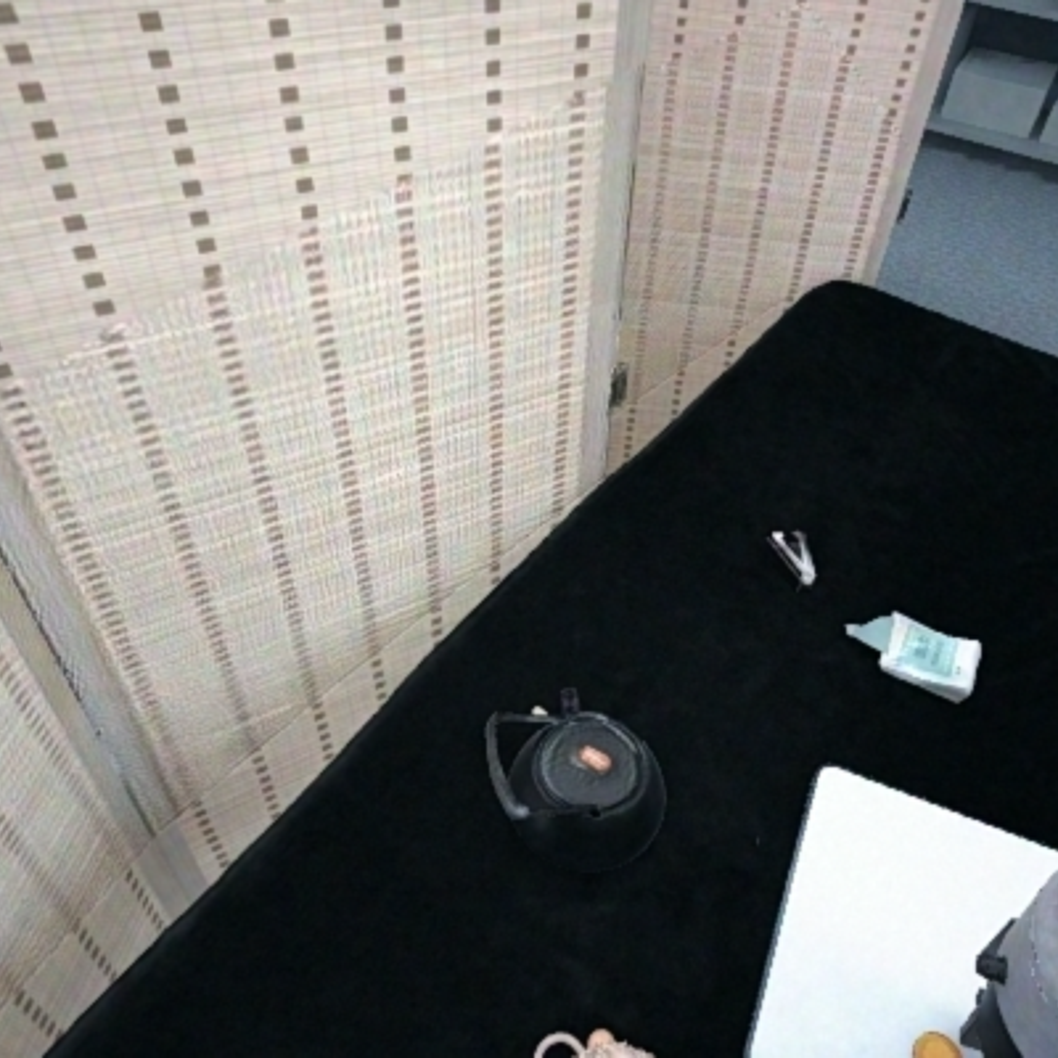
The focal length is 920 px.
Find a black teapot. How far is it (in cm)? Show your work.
Pixel: (585, 757)
Edges: (539, 759), (639, 768)
Size in the image = √((639 - 539)² + (768 - 759)²) = 100 px
Physical size ≈ 6.7 cm
Distance from the camera = focal length × physical size / size in the image = 920 × 6.7 / 100 = 61.6 cm
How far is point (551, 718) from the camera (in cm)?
63.2
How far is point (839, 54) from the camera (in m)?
1.040
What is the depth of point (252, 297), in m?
0.595
